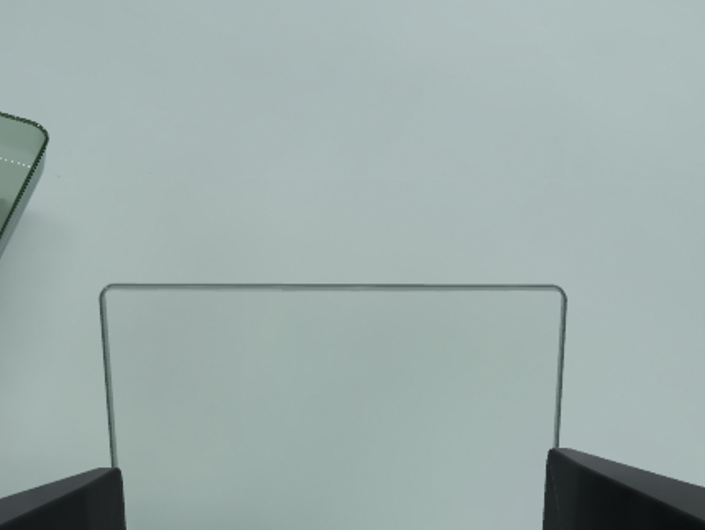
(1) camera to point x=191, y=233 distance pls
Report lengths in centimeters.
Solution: 33 cm.
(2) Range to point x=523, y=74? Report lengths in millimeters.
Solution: The depth is 426 mm.
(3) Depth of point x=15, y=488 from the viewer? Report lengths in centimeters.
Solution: Estimated at 27 cm.
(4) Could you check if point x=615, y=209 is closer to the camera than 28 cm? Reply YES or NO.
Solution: NO.
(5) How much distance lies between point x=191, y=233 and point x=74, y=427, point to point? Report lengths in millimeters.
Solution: 75 mm or so.
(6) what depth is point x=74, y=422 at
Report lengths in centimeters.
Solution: I'd estimate 28 cm.
